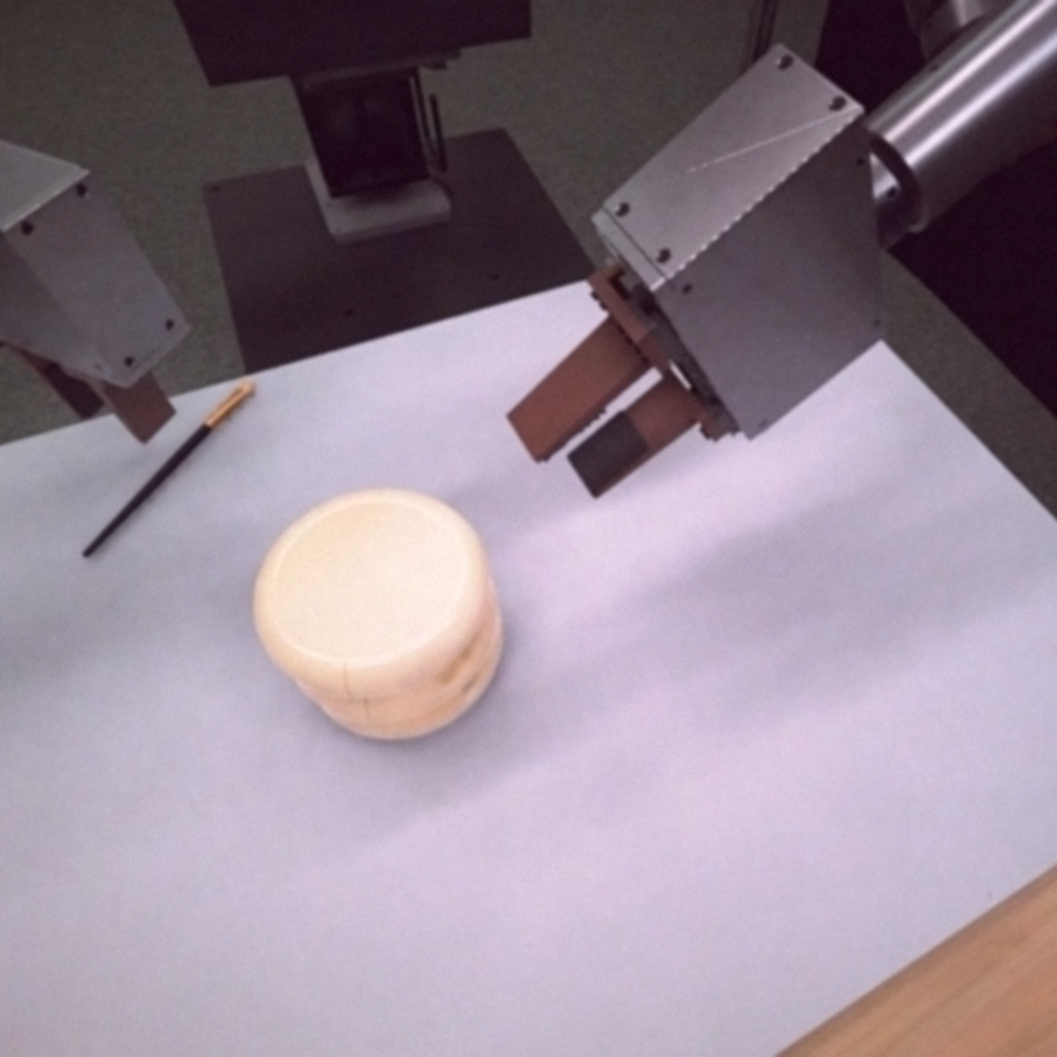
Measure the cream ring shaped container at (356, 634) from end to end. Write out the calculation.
Actual span ≈ 12.3 cm
Opposite edges: (296, 521), (478, 695)
Span in the image = sqrt((478 - 296)^2 + (695 - 521)^2) = 252 px
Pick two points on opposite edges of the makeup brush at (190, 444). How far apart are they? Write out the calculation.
Actual span ≈ 15.2 cm
Opposite edges: (83, 557), (250, 381)
Span in the image = sqrt((250 - 83)^2 + (557 - 381)^2) = 243 px
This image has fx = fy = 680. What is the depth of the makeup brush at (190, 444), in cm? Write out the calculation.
Distance from the camera = focal length * actual span / span in the image = 680 * 15.2 / 243 = 42.5 cm
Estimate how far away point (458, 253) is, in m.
0.950
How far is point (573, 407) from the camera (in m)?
0.272
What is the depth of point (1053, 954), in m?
0.344
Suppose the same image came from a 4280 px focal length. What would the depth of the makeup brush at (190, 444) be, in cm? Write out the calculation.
Distance from the camera = focal length * actual span / span in the image = 4280 * 15.2 / 243 = 267.7 cm
